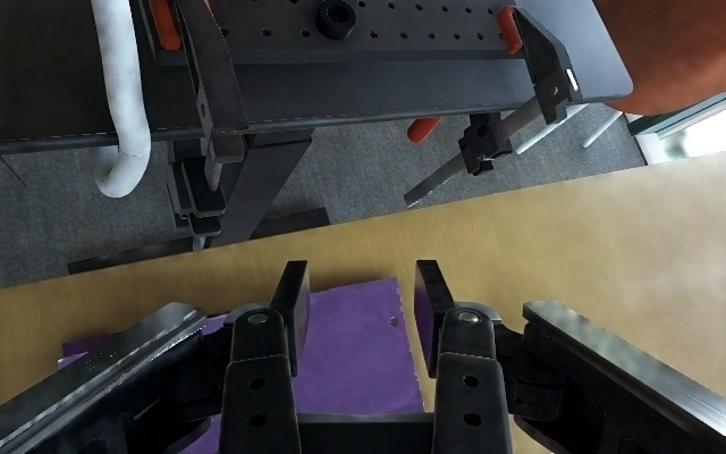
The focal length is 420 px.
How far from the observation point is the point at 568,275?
1.522 ft

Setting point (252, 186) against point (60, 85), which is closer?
point (60, 85)

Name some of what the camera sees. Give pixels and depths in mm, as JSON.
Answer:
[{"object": "white cable", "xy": [114, 49], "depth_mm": 184}, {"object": "black ring", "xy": [323, 20], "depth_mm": 257}]

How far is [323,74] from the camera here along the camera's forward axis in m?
0.27

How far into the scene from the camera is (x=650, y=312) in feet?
1.65

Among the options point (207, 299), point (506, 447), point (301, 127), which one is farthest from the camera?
point (207, 299)

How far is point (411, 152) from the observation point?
4.557ft

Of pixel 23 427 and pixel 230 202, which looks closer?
pixel 23 427

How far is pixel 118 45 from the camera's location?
18.4 cm

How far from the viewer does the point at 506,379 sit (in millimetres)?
98

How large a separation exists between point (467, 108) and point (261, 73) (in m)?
0.16

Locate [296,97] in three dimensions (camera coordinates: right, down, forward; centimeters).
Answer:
(-4.1, -8.1, 26.0)

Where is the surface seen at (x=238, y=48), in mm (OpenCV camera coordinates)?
(-70, -101, 236)

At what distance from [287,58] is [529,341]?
0.736 ft

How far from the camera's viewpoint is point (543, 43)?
1.081 feet

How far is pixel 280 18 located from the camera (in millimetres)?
255

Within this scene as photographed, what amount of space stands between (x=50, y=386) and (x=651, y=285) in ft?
2.01

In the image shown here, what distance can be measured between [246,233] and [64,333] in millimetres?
612
